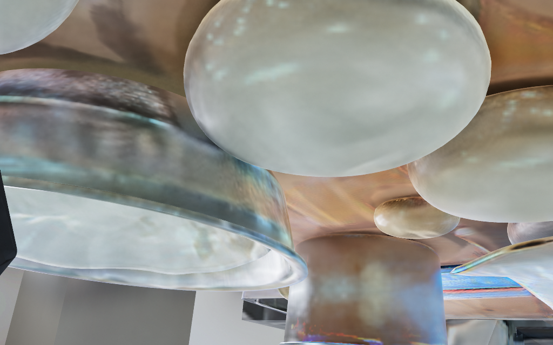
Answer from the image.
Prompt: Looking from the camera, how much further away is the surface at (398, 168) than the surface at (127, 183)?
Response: Close to 0.107 m.

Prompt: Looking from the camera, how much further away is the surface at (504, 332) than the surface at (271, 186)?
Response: Close to 0.554 m.

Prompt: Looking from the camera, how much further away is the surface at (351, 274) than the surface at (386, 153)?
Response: Close to 0.202 m.

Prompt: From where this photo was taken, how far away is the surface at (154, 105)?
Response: Its depth is about 0.195 m.

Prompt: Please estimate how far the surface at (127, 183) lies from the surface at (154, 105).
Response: Close to 0.038 m.

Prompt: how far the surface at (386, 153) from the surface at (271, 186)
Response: The distance is about 0.060 m.

